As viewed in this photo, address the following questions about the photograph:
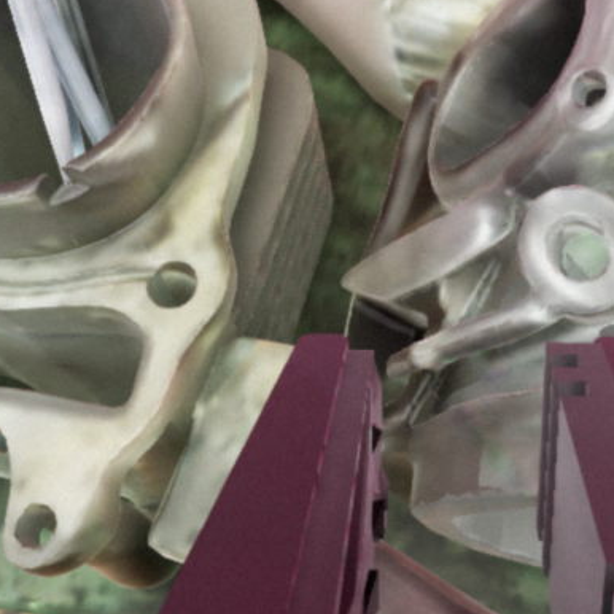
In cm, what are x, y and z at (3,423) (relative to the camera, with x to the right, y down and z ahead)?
(-5.1, 2.0, 15.2)

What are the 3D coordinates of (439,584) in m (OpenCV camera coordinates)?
(0.016, 0.033, 0.102)

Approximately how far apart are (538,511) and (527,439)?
51 mm

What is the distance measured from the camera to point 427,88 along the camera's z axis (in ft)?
0.583

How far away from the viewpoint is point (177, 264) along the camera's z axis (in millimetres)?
161

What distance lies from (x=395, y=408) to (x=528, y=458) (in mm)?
34

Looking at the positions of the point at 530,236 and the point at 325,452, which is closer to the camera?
the point at 325,452

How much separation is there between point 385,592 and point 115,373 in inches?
4.21

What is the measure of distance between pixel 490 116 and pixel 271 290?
63 mm

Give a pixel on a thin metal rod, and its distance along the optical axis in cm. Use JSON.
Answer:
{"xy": [83, 96], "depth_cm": 18.3}

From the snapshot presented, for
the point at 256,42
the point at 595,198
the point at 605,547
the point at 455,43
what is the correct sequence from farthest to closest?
the point at 455,43 → the point at 256,42 → the point at 595,198 → the point at 605,547

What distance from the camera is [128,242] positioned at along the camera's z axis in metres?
0.163

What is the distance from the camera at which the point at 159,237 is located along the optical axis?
16.2cm

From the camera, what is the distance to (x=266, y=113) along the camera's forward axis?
0.195 m

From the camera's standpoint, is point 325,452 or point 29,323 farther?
point 29,323

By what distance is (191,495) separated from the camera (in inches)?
6.41

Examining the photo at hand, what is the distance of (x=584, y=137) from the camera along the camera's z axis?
0.122m

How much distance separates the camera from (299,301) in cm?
22.8
